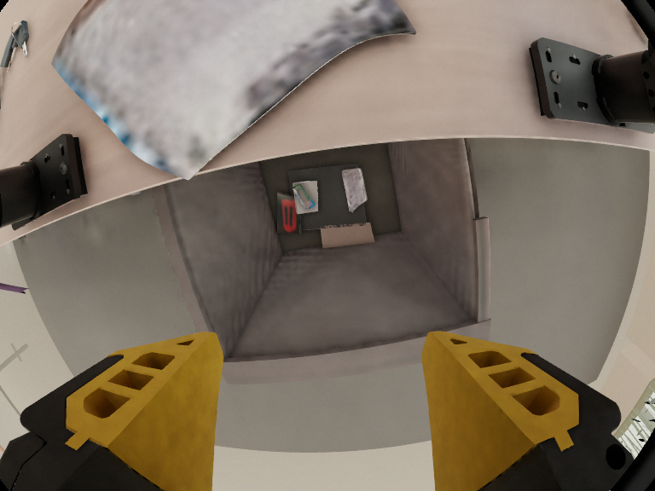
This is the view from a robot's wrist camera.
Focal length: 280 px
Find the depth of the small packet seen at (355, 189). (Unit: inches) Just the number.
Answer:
30.9
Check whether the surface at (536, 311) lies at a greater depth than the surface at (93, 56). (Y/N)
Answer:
Y
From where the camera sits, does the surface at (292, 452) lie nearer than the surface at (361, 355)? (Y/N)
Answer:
N
